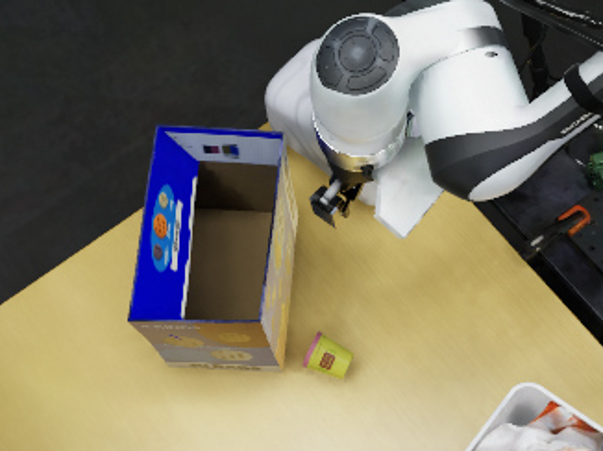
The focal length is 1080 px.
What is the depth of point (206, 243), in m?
1.516
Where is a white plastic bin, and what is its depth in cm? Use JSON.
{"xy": [524, 407], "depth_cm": 130.0}
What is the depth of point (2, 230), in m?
2.398
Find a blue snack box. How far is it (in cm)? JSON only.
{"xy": [237, 215], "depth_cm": 152.5}
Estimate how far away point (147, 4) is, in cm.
255.8
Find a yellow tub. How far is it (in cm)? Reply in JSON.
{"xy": [335, 361], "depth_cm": 139.6}
